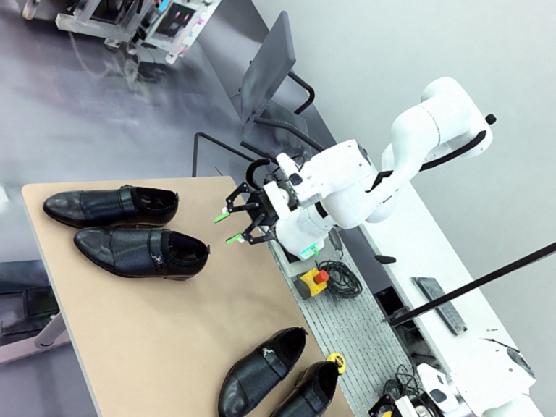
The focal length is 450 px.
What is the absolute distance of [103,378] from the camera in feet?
2.626

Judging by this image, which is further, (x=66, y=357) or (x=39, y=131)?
(x=39, y=131)

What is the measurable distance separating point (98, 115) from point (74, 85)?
20.3 centimetres

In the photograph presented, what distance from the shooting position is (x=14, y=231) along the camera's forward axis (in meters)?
1.758

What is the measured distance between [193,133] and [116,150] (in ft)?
2.016

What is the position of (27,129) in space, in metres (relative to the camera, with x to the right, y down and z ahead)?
(-1.140, -0.360, 2.047)

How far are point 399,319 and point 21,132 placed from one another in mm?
1787

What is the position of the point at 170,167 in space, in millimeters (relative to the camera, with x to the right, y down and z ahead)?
(-605, -230, 2533)

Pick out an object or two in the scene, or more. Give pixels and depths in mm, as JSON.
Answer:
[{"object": "black shoe", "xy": [247, 382], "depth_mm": 937}, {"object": "grey flat panel", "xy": [449, 321], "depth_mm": 1792}, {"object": "emergency stop button", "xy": [310, 286], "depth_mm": 1450}]

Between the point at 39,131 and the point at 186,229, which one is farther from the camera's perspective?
the point at 39,131

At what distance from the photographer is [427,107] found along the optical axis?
104.2 centimetres

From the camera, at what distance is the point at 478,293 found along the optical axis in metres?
2.178

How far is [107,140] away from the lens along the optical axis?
2333mm

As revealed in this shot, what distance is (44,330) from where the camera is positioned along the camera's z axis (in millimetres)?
1500

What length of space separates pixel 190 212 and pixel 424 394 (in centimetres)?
68.4

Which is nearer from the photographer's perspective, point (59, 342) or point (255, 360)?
point (255, 360)

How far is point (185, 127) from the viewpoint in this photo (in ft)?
9.243

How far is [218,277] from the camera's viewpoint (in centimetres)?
110.9
